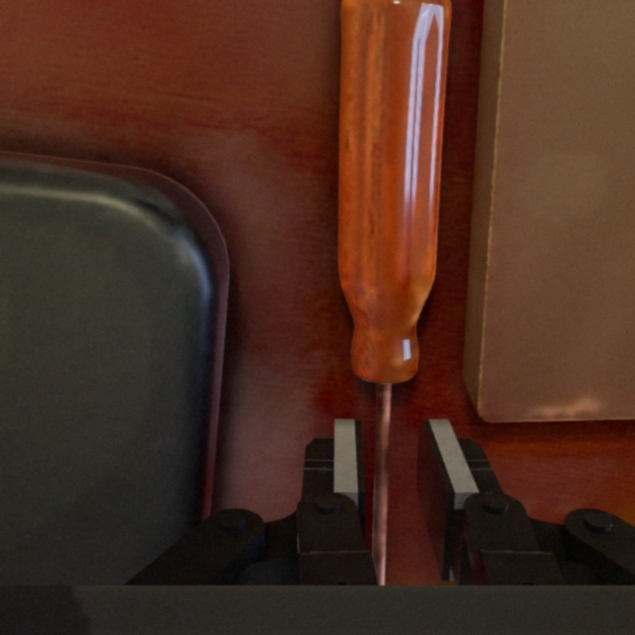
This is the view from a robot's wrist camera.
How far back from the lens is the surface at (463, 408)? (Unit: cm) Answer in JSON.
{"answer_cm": 20.6}
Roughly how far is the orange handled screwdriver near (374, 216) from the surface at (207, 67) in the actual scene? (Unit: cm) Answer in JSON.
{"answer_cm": 5.4}
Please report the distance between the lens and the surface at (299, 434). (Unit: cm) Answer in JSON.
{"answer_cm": 20.8}
